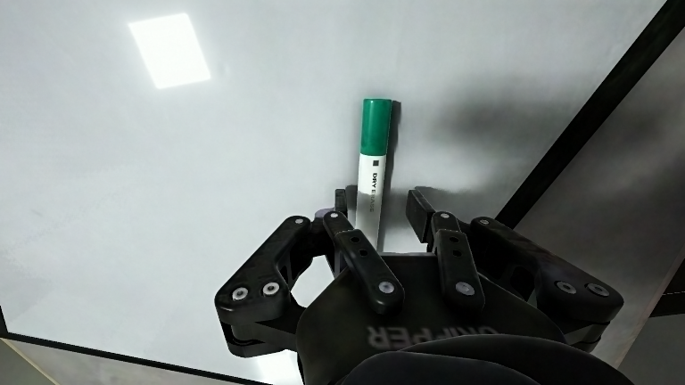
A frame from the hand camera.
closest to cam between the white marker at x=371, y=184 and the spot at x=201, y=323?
white marker at x=371, y=184
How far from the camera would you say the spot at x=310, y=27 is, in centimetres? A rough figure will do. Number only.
13
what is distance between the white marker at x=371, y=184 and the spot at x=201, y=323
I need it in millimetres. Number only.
235
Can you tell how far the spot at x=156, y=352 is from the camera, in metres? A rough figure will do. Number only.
0.26
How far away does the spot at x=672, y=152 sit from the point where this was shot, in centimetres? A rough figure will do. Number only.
19
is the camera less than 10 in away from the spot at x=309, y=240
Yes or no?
Yes
